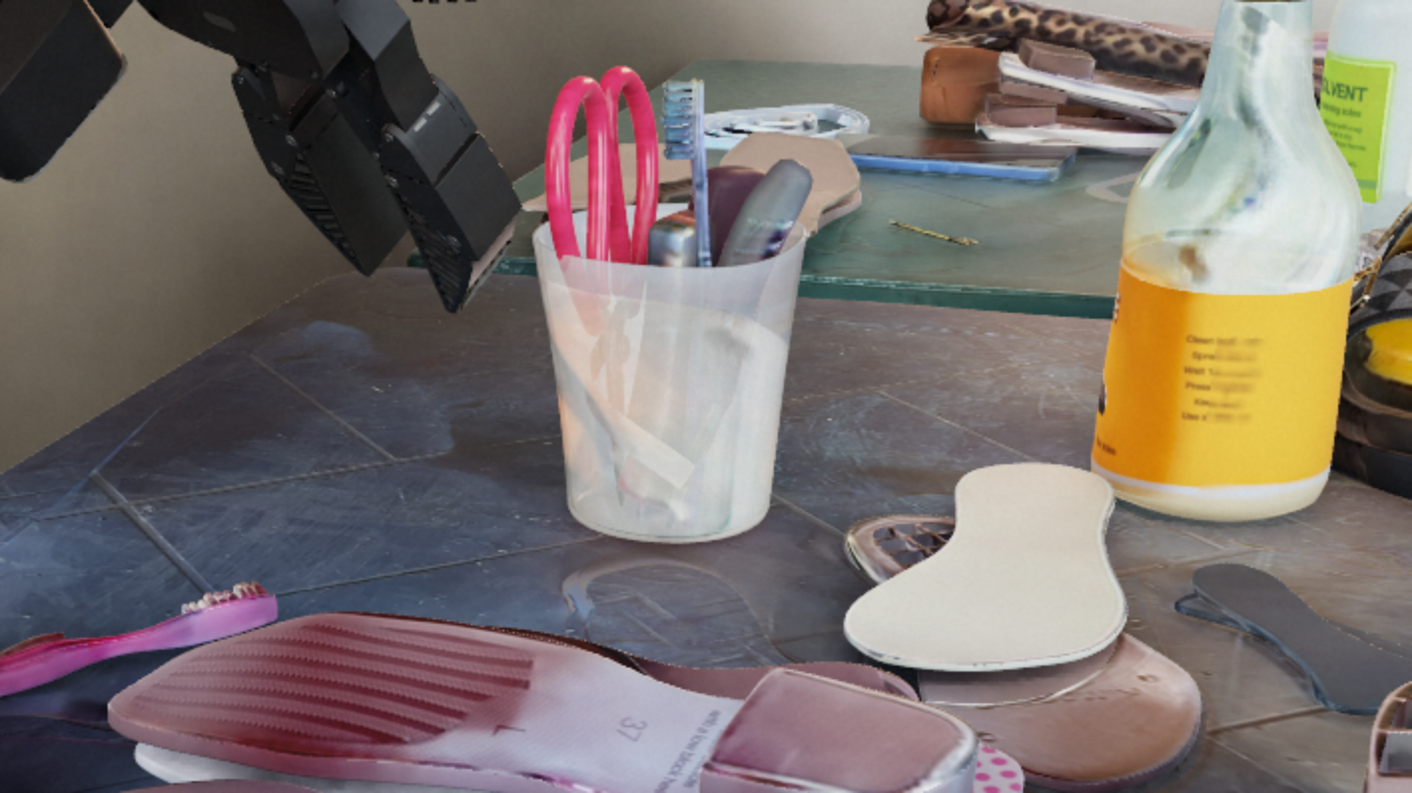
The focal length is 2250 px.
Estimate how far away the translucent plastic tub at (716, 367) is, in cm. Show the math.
Real size ≈ 9.2 cm
Opposite edges: (554, 372), (783, 385)
Apparent size = sqrt((783 - 554)^2 + (385 - 372)^2) = 229 px
Distance = focal length * real size / apparent size = 2250 * 9.2 / 229 = 90.4 cm
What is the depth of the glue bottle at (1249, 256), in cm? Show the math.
Real size ≈ 8.8 cm
Opposite edges: (1123, 240), (1354, 271)
Apparent size = sqrt((1354 - 1123)^2 + (271 - 240)^2) = 233 px
Distance = focal length * real size / apparent size = 2250 * 8.8 / 233 = 85.0 cm
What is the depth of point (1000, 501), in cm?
91.6
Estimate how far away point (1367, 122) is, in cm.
130.9
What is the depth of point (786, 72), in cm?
201.9
